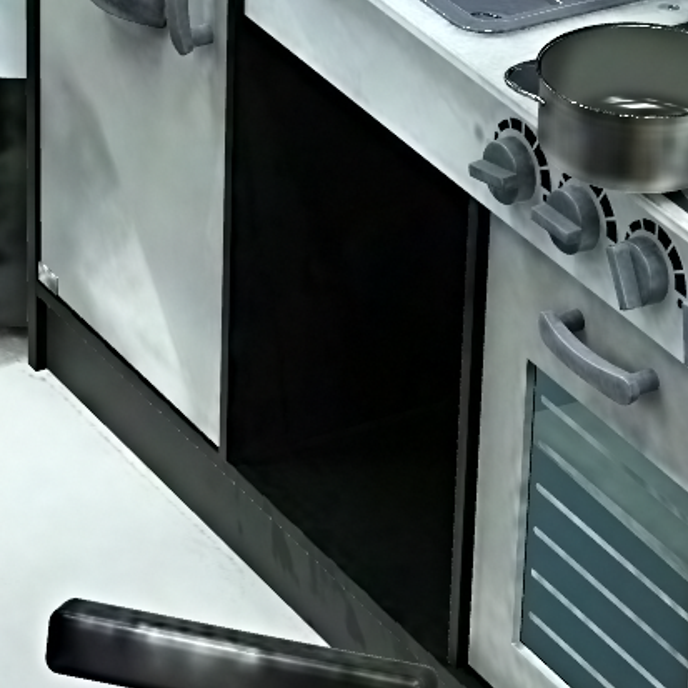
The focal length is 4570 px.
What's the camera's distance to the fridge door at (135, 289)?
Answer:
3.24 meters
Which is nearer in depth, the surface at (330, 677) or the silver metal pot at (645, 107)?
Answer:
the surface at (330, 677)
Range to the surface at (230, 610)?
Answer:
3.15 meters
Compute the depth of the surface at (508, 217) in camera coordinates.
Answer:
2.76 meters
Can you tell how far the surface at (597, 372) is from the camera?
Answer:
2.66 meters
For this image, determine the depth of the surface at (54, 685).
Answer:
3.07 meters
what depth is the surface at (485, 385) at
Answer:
2.84 meters
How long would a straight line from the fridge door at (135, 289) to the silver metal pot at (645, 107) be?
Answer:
0.66 meters
